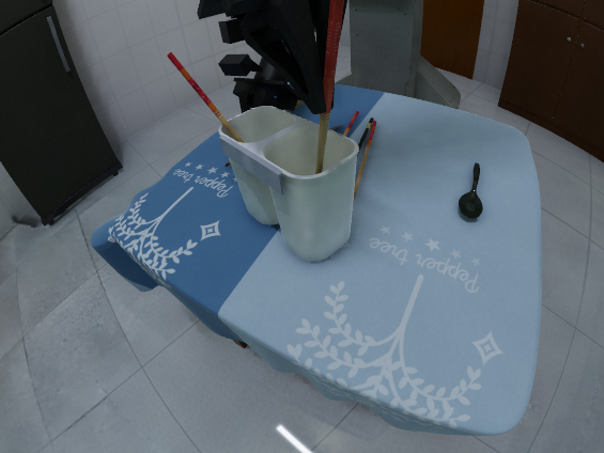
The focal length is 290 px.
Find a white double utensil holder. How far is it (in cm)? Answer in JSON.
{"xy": [283, 187], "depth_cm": 24.4}
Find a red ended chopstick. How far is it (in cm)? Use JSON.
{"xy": [336, 5], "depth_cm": 11.8}
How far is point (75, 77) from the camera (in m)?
0.96
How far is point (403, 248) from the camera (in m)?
0.32
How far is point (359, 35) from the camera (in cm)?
69.3
